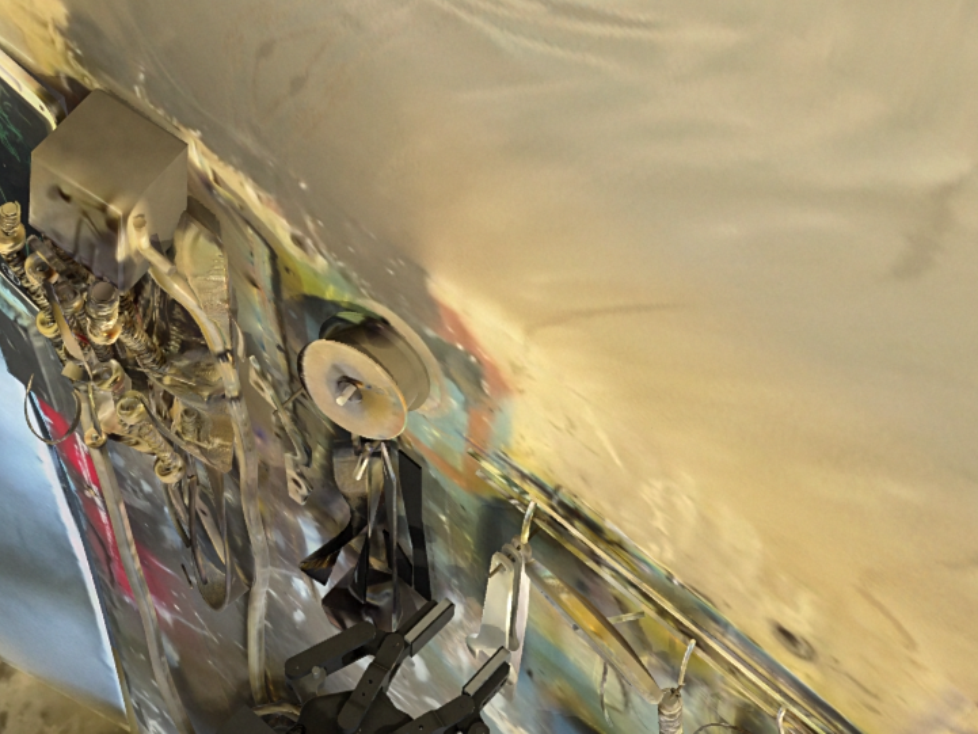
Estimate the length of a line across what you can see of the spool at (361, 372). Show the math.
Real size ≈ 6.6 cm
Endpoints: (318, 337), (408, 412)
Size in the image = sqrt((408 - 318)^2 + (412 - 337)^2) = 117 px
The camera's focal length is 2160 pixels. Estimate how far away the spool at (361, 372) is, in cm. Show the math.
Depth = focal length * real size / size in the image = 2160 * 6.6 / 117 = 121.8 cm
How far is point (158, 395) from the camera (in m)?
1.517
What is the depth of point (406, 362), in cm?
123.6
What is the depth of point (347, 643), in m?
1.285
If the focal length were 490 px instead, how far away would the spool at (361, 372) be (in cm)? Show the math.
Depth = focal length * real size / size in the image = 490 * 6.6 / 117 = 27.6 cm
